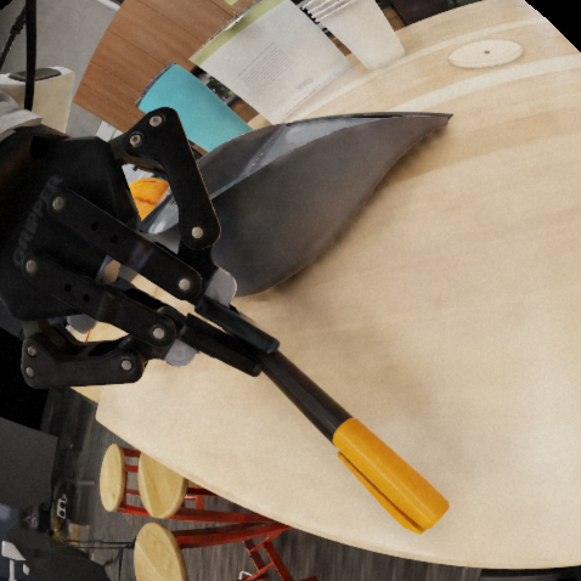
the stool located at (113, 486) ↔ the stacked white cups located at (336, 12) distance: 152 cm
farther of the lidded box located at (258, 65) and point (220, 563): Point (220, 563)
viewer distance to the stacked white cups located at (336, 12): 21 cm
measured depth of the stool located at (113, 486): 84 cm
